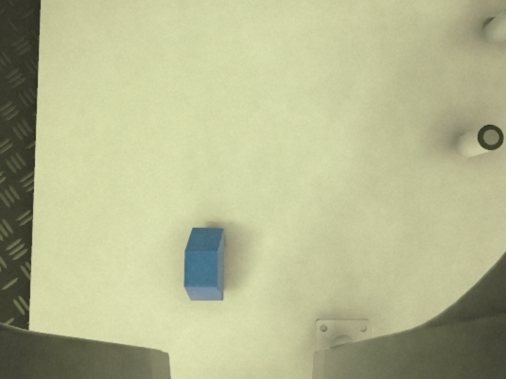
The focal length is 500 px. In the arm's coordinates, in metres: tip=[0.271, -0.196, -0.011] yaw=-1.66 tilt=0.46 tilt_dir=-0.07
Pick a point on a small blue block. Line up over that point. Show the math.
Small blue block: pixel (203, 261)
Where the gripper would land: (250, 317)
Gap right in the picture: about -0.012 m
Gap up in the picture: about 0.020 m
Picture right, in the arm's axes = (cos(yaw), sin(yaw)) = (cos(-1.66), sin(-1.66)) = (-0.089, -0.996)
Picture up, in the arm's axes = (-sin(yaw), cos(yaw)) = (0.996, -0.089)
Move = gap right * picture right + gap up * picture up = -0.012 * (-0.089, -0.996) + 0.020 * (0.996, -0.089) = (0.021, 0.010) m
New position = tip + move = (0.271, -0.196) + (0.021, 0.010) = (0.292, -0.186) m
Length of the move = sqrt(0.021^2 + 0.010^2) = 0.023 m
Already lined up (within 0.02 m)? 0.023 >= 0.02, so no
